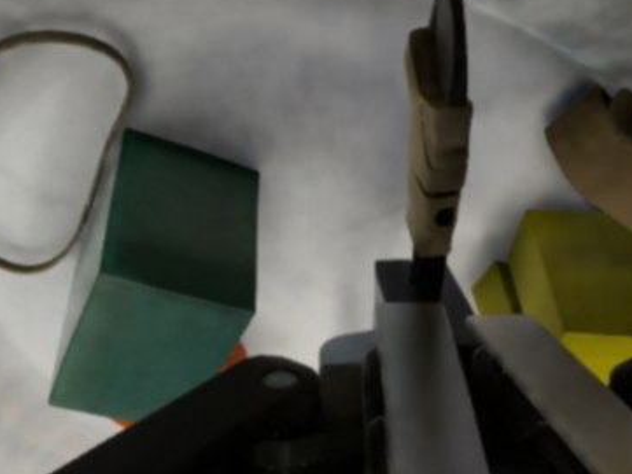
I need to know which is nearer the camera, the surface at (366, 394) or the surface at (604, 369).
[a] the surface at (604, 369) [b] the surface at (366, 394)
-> b
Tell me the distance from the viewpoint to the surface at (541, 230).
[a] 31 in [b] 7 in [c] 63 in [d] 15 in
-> b
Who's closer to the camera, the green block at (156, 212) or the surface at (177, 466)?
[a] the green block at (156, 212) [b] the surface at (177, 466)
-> b
